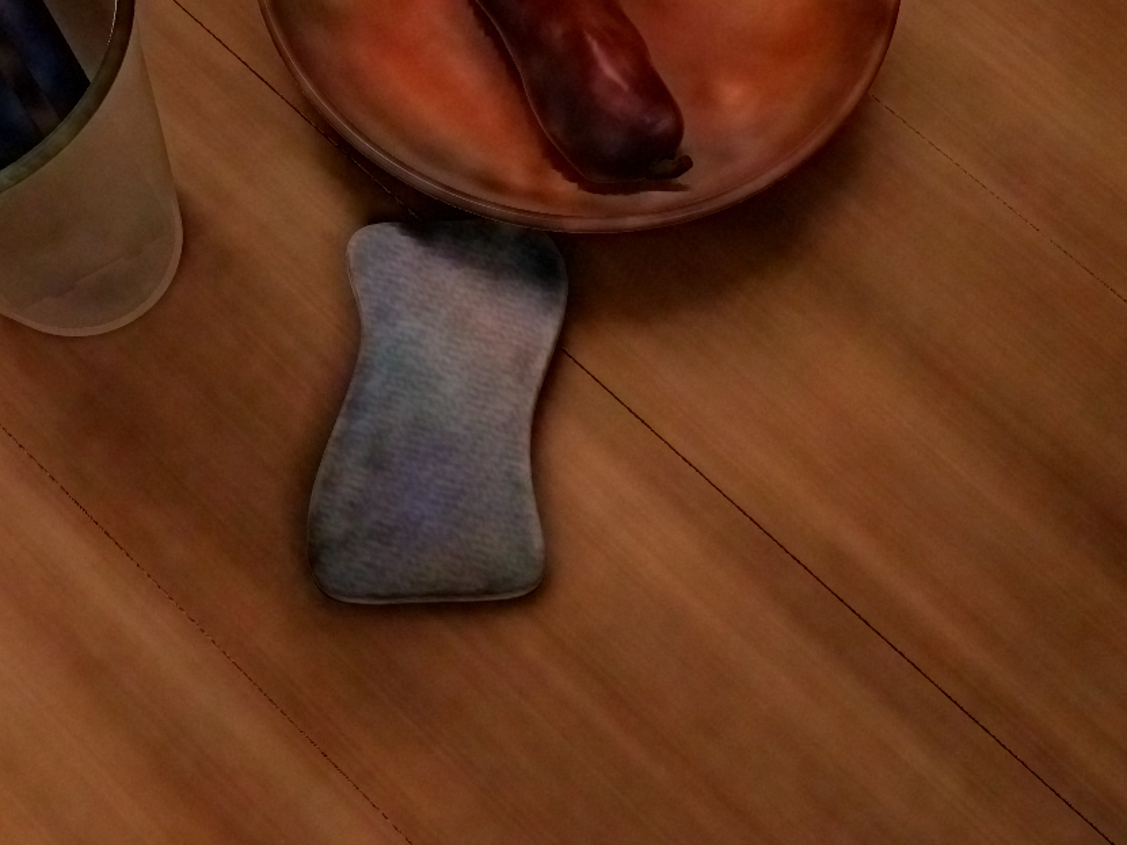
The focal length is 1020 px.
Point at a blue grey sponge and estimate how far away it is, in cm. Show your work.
Location: (422, 430)
Endpoints: (421, 603), (452, 221)
Size in the image = sqrt((452 - 421)**2 + (603 - 221)**2) = 383 px
Actual size ~ 12.3 cm
Distance from the camera = focal length * actual size / size in the image = 1020 * 12.3 / 383 = 32.8 cm
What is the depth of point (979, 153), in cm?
36.3
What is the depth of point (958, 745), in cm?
31.8
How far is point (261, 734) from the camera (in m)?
0.31
